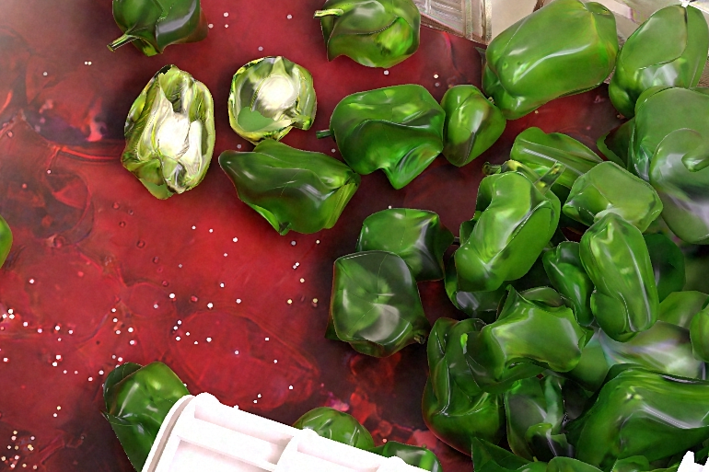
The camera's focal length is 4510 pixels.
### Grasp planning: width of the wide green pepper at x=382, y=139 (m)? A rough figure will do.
0.1m or so.

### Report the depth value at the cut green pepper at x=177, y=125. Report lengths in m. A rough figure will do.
3.9m, roughly.

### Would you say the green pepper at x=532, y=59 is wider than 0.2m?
No.

